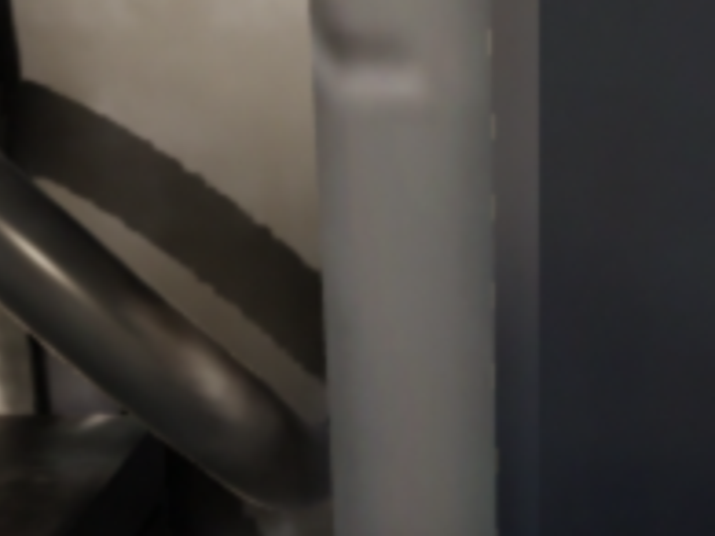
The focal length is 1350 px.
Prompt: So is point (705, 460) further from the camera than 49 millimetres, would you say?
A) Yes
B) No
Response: A

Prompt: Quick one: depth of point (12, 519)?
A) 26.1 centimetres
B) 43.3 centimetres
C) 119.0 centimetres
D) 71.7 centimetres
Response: A

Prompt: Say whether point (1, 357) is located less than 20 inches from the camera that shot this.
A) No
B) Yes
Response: B

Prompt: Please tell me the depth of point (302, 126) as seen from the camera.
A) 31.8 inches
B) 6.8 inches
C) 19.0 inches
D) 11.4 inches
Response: D

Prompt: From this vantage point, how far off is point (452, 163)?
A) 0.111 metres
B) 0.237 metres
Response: A

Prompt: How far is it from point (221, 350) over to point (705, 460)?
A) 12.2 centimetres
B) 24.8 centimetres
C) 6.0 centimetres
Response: A

